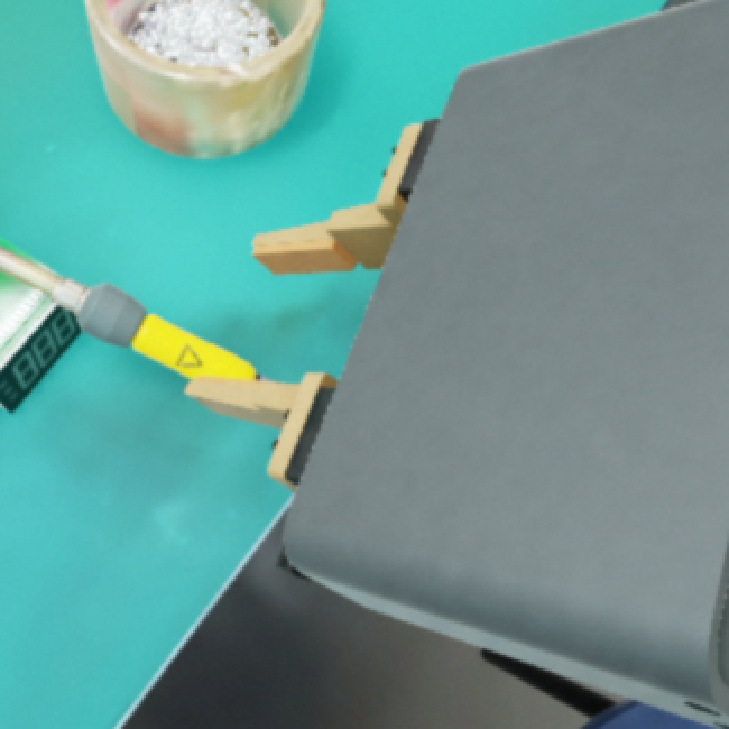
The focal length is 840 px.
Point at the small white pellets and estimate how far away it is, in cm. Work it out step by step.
Pixel: (220, 39)
Edges: (178, 38), (230, 24)
Apparent size = sqrt((230 - 178)**2 + (38 - 24)**2) = 54 px
Real size ~ 2.2 cm
Depth = focal length * real size / apparent size = 840 * 2.2 / 54 = 34.2 cm
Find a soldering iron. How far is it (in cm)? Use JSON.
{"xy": [187, 353], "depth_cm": 30.0}
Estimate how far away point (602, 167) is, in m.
0.17
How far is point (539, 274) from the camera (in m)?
0.17
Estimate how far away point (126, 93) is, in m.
0.33
